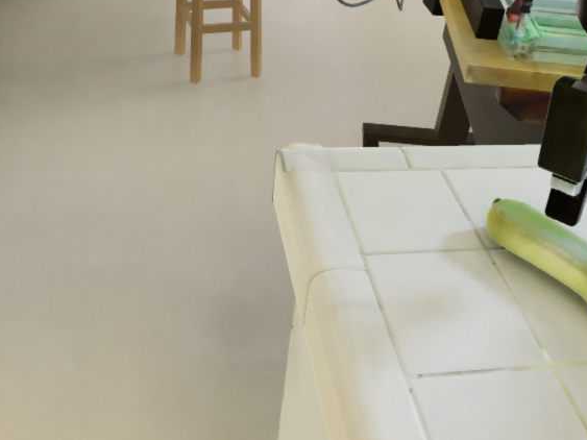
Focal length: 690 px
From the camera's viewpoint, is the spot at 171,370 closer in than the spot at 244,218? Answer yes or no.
yes

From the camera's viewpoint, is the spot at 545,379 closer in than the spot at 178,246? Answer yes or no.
yes

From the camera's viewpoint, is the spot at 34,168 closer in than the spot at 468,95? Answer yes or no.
no

